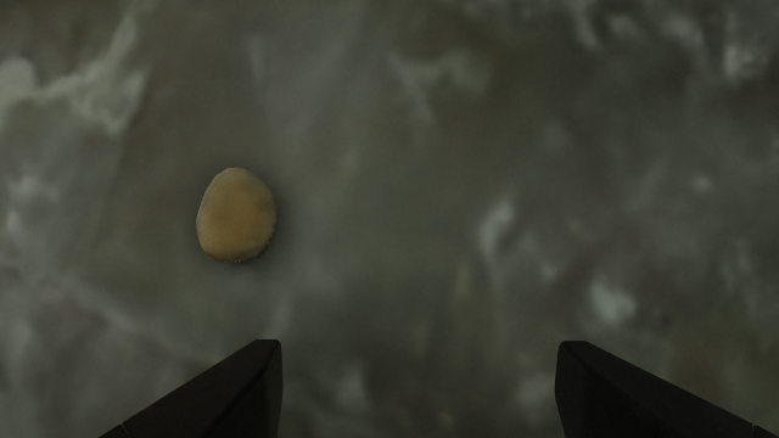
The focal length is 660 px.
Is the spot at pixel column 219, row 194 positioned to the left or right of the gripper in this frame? left
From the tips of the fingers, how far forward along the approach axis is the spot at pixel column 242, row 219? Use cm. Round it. 10
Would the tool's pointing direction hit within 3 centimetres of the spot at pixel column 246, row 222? No
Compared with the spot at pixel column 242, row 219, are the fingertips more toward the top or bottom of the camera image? Bottom
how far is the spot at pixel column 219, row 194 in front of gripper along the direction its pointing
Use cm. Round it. 10
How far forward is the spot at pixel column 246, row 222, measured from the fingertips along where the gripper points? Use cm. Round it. 10
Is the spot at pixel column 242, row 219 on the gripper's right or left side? left
